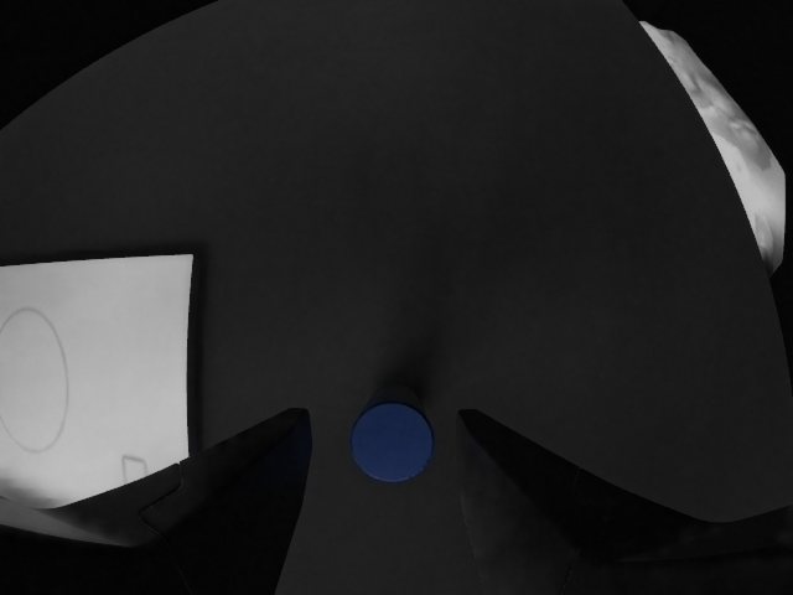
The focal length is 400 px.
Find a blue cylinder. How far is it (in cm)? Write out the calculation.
Location: (384, 439)
Endpoints: (351, 453), (426, 416)
Size in pixels = √((426 - 351)² + (453 - 416)²) = 84 px
Physical size ≈ 1.6 cm
Depth = focal length × physical size / size in pixels = 400 × 1.6 / 84 = 7.6 cm
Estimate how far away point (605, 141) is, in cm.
13.4
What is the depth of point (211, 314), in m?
0.124
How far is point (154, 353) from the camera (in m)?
0.116
